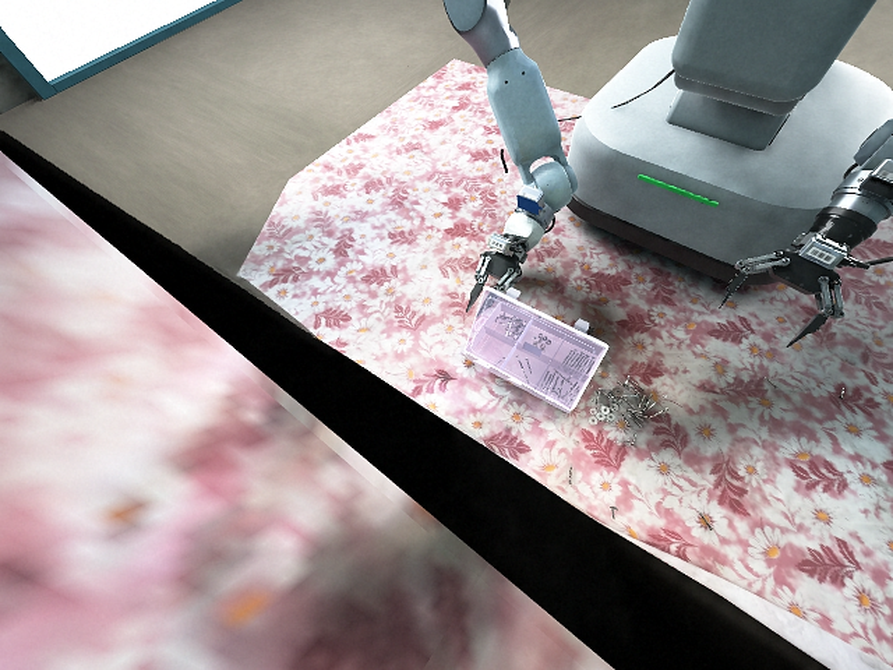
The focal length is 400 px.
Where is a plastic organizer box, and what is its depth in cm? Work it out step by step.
Pixel: (500, 330)
Opposite edges: (475, 316), (592, 375)
Apparent span = sqrt((592 - 475)**2 + (375 - 316)**2) = 131 px
Actual span ~ 23.9 cm
Distance from the camera = focal length * actual span / apparent span = 400 * 23.9 / 131 = 73.0 cm
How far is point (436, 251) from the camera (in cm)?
103.8
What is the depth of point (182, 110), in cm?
150.7
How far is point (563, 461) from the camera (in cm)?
74.1
